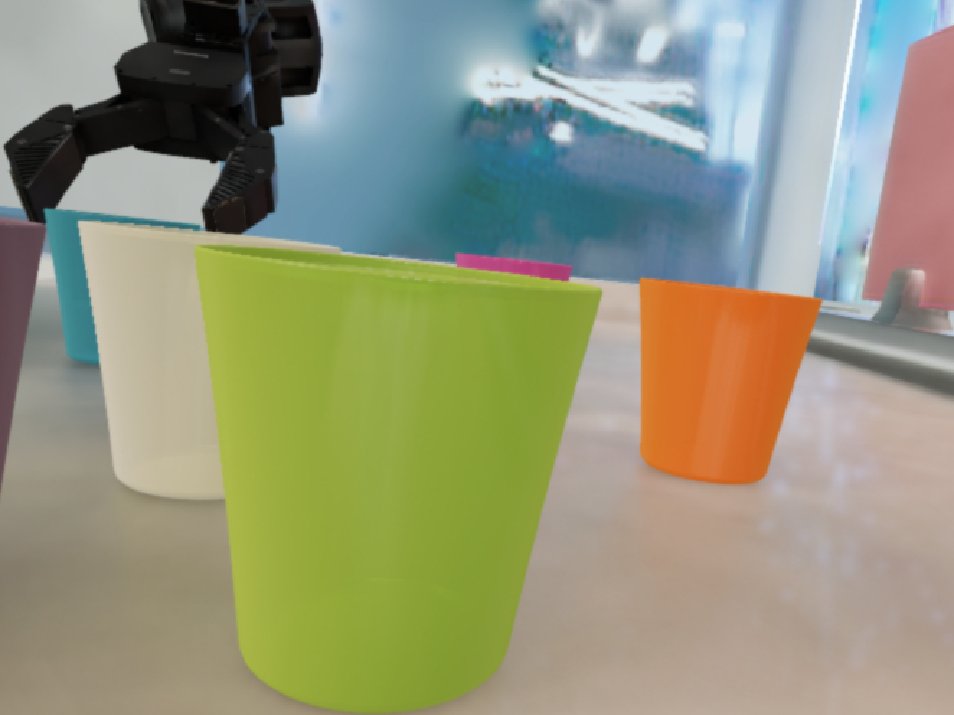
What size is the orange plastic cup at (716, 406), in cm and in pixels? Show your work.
True size ~ 8.4 cm
Endpoints: (708, 482), (731, 286)
Size in pixels = sqrt((731 - 708)**2 + (482 - 286)**2) = 197 px
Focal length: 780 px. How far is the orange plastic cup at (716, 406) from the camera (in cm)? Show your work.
Depth = focal length * true size / size in pixels = 780 * 8.4 / 197 = 33.3 cm
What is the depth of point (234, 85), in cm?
51.8
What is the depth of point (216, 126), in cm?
51.0
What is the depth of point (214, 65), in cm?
53.2
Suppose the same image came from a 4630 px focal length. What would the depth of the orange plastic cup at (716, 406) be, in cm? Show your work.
Depth = focal length * true size / size in pixels = 4630 * 8.4 / 197 = 197.4 cm
